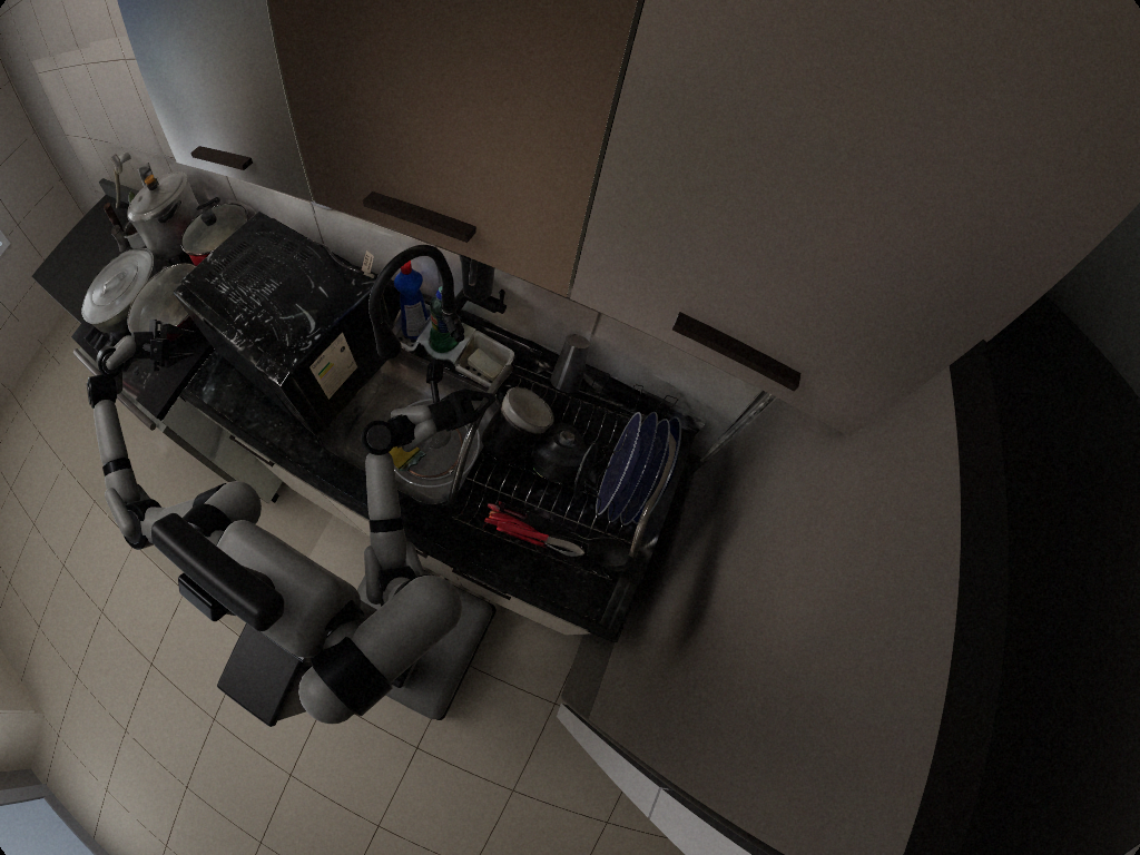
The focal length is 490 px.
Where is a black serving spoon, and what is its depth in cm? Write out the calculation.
Position in the image: (609, 547)
Edge pixels: (519, 507), (632, 564)
Size in the image = sqrt((632 - 519)^2 + (564 - 507)^2) = 127 px
Physical size ≈ 26.4 cm
Depth = focal length * physical size / size in the image = 490 * 26.4 / 127 = 101.9 cm
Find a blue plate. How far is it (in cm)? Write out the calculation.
Position in the image: (611, 490)
Edge pixels: (602, 513), (641, 415)
Size in the image = sqrt((641 - 602)^2 + (513 - 415)^2) = 105 px
Physical size ≈ 21.0 cm
Depth = focal length * physical size / size in the image = 490 * 21.0 / 105 = 98.0 cm
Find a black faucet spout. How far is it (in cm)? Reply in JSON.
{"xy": [390, 344], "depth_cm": 84.6}
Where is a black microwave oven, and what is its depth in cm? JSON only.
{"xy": [313, 365], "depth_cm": 88.3}
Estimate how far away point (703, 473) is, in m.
1.11
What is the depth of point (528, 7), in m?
0.27
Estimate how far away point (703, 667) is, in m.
0.68
